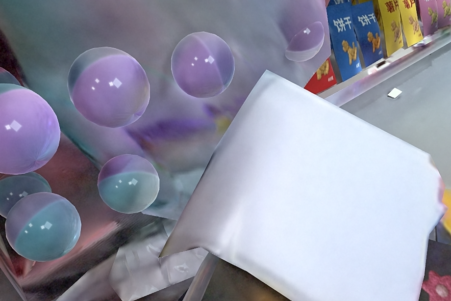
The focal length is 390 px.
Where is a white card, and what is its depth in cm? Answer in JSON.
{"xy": [354, 225], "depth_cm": 31.6}
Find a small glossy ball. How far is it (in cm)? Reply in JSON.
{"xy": [139, 178], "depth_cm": 38.5}
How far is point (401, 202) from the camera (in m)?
0.358
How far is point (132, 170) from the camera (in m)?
0.385
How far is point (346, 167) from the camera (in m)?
0.356
